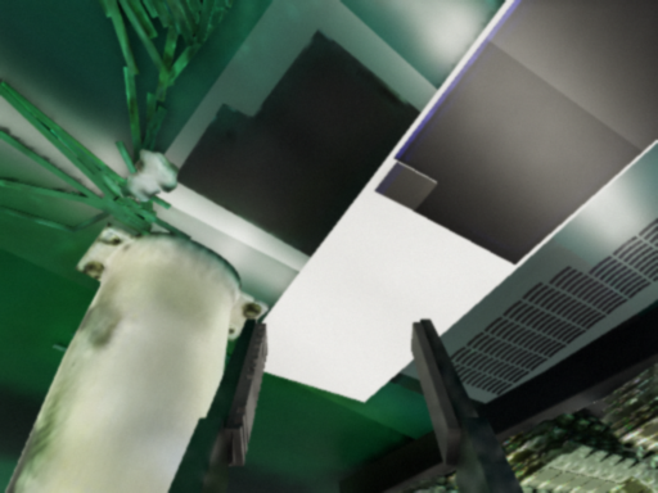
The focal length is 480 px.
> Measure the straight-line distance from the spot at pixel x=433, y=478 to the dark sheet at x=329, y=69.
13.3 inches.
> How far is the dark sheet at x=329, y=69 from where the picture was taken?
7.7 inches.
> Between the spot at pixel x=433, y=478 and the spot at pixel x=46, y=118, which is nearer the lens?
The spot at pixel x=46, y=118.
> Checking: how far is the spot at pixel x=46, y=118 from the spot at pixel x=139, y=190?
1.9 inches.
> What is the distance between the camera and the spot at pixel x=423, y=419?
15.2 inches.
